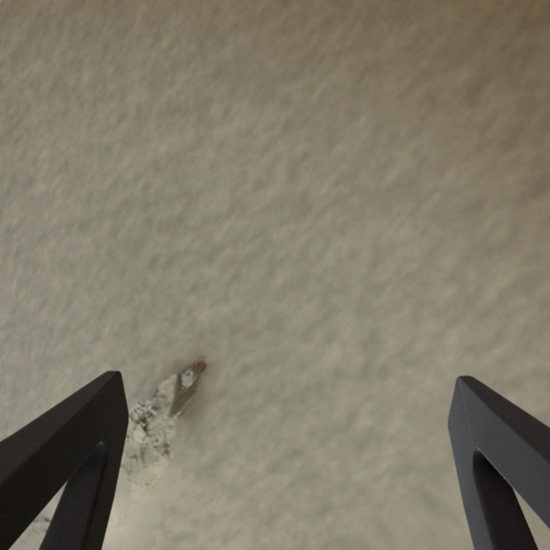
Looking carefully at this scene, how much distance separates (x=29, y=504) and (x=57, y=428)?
0.012 metres

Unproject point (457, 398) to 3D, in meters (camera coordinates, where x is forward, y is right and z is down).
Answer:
(0.110, 0.037, 0.025)

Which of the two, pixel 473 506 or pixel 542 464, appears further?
pixel 473 506

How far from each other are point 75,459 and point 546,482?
0.072m

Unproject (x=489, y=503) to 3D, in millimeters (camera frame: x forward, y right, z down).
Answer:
(98, 39, 41)

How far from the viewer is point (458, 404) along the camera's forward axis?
110mm

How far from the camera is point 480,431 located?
9.8 cm

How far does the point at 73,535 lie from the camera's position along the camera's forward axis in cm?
9.5

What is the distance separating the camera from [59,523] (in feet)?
0.315

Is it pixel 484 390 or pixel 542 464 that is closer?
pixel 542 464

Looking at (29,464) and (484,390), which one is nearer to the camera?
(29,464)

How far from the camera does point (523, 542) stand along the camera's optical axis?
94mm

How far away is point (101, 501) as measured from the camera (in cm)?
10.1

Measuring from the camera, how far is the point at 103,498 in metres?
0.102

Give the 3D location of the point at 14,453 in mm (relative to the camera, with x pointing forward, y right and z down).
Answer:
(75, -37, 25)

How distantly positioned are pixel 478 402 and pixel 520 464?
0.054 feet

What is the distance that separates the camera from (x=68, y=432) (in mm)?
86

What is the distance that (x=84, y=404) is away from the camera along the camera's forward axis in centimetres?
9.3

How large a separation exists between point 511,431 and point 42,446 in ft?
0.235
